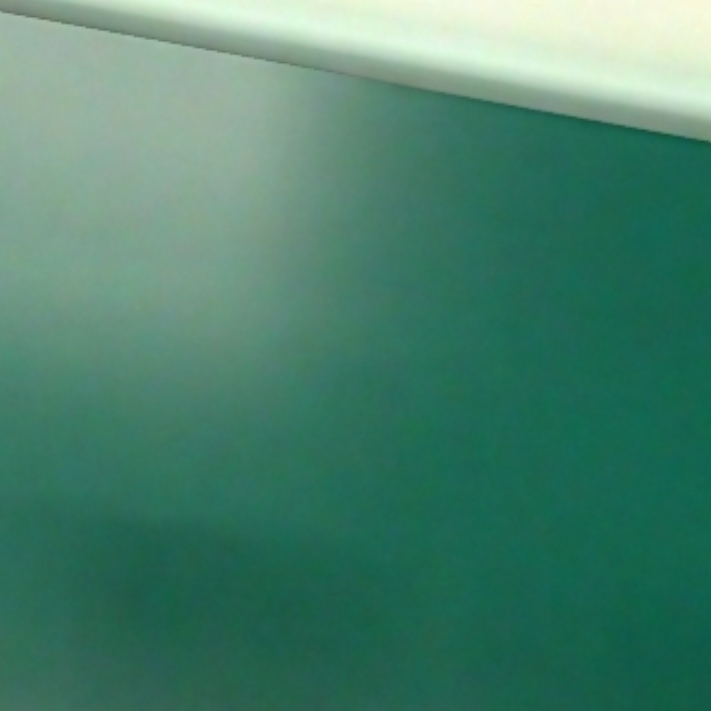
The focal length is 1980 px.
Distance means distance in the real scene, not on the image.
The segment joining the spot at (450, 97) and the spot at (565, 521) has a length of three centimetres.
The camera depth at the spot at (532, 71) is fourteen centimetres.
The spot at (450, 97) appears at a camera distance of fourteen centimetres.
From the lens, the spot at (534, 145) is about fourteen centimetres away.
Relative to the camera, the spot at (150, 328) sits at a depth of fourteen centimetres.
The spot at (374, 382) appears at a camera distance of fourteen centimetres.
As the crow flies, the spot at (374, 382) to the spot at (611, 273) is two centimetres.
